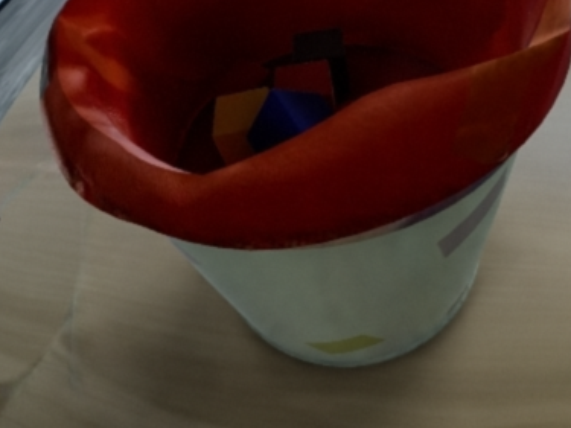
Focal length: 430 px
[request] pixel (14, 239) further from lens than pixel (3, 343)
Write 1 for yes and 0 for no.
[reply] 1
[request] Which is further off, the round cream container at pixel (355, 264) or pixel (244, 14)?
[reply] pixel (244, 14)
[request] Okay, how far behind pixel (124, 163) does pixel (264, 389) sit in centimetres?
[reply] 15.3 centimeters
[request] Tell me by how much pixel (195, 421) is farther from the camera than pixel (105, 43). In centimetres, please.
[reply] 10.6 centimeters
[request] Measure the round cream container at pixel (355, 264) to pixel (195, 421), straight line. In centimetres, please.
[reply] 20.0 centimeters
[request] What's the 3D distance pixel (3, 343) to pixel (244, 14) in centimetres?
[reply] 34.8 centimeters
